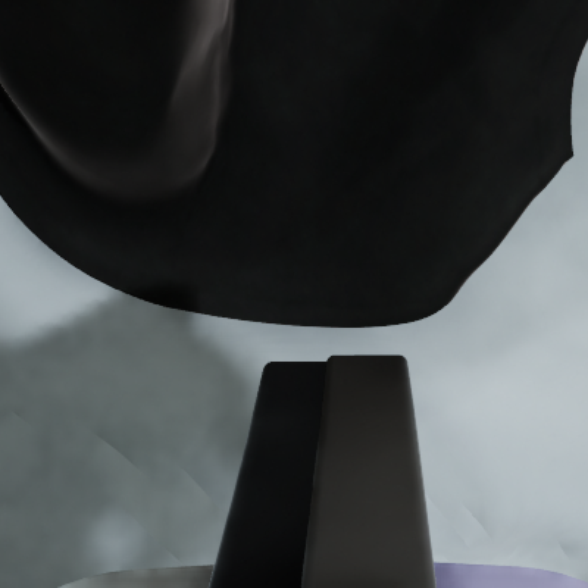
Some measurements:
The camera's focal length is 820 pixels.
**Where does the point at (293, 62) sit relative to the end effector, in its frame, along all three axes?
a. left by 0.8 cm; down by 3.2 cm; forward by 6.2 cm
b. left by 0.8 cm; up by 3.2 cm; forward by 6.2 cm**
b

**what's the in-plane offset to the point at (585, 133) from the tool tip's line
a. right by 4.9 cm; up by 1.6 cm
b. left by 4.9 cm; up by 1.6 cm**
a

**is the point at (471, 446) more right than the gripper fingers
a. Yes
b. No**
a

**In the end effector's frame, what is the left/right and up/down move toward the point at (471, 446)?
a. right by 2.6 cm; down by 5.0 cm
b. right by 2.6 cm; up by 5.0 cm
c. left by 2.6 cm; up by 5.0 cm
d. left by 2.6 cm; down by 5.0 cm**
a

